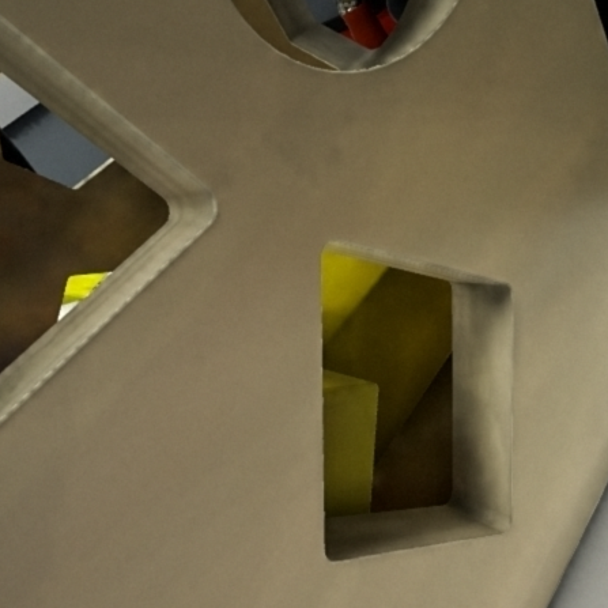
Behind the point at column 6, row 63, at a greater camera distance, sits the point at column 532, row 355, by 1.7 inches.
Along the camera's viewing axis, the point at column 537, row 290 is 3.4 inches out.
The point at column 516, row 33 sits 3.1 inches from the camera.
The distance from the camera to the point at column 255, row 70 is 2.1 inches.
